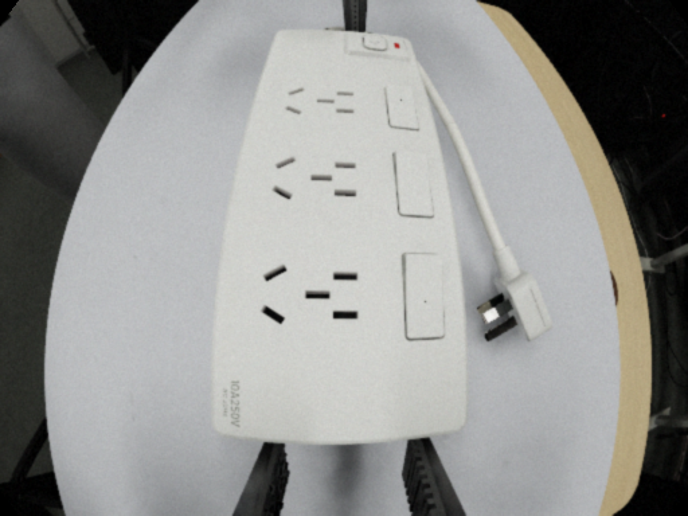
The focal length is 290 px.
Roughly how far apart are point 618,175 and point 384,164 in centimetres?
173.3

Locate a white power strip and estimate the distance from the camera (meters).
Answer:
[303, 368], 0.084 meters

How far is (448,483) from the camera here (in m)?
0.063

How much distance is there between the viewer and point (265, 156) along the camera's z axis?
0.348 feet

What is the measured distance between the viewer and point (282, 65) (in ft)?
0.413

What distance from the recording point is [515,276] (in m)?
0.134

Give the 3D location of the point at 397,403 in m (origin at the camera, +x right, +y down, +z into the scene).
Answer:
(0.017, 0.047, 0.082)

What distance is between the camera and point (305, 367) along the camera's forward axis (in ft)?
0.275

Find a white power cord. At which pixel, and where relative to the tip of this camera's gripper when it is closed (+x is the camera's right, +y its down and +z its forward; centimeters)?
[523, 289], offset (8.9, -5.9, 3.5)

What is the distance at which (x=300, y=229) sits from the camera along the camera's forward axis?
0.321 feet

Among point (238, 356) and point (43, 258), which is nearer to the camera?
point (238, 356)

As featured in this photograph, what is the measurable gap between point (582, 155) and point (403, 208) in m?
0.293

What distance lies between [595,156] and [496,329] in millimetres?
278

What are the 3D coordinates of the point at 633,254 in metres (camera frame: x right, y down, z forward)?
(0.307, -0.004, 0.192)

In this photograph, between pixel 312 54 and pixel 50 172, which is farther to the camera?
pixel 50 172

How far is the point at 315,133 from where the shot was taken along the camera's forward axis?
11.1 cm

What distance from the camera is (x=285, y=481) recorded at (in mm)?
82

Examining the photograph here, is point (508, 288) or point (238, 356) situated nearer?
point (238, 356)

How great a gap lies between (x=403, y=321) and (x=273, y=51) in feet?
0.511
